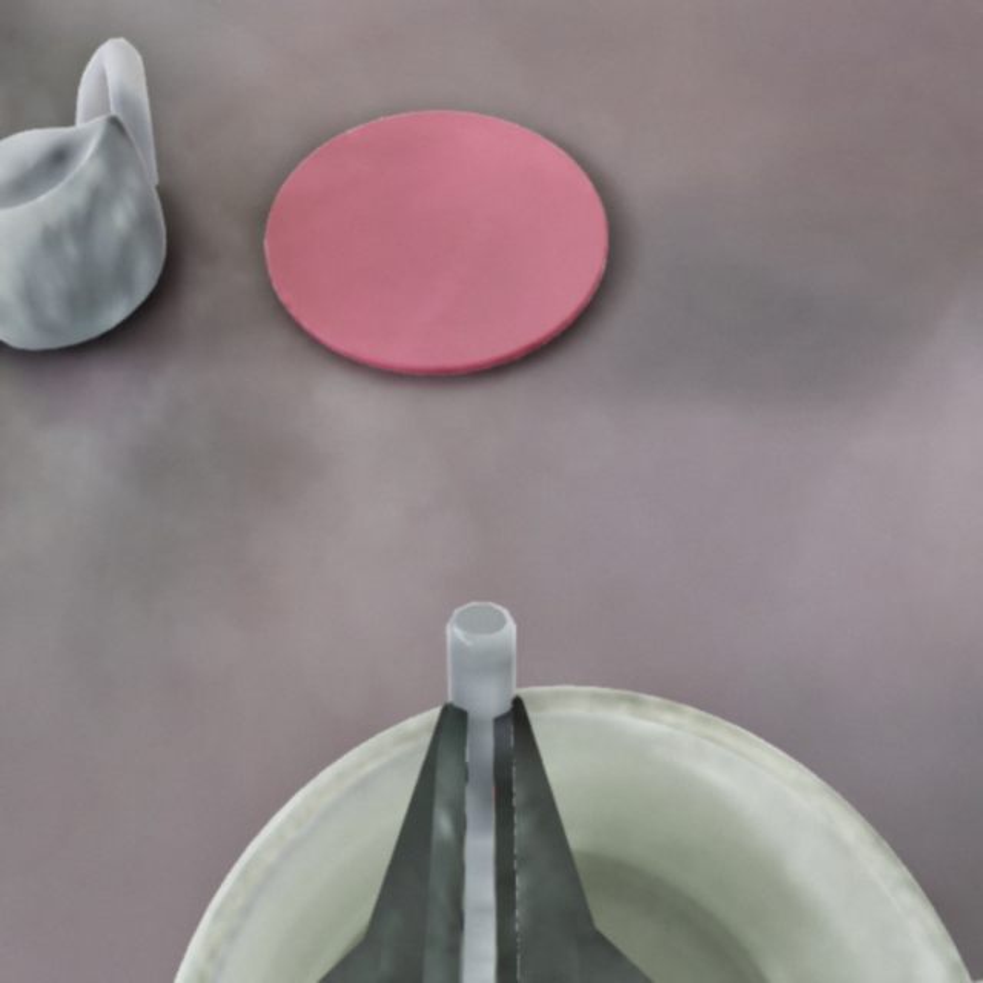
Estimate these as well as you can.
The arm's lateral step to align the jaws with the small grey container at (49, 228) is 9.9 centimeters left.
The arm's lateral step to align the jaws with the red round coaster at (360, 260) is 3.3 centimeters left.
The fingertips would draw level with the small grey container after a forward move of 16.0 centimeters.
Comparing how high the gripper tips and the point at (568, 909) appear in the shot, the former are higher.
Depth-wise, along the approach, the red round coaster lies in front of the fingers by 18.9 centimeters.
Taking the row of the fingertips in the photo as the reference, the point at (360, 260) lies above it.
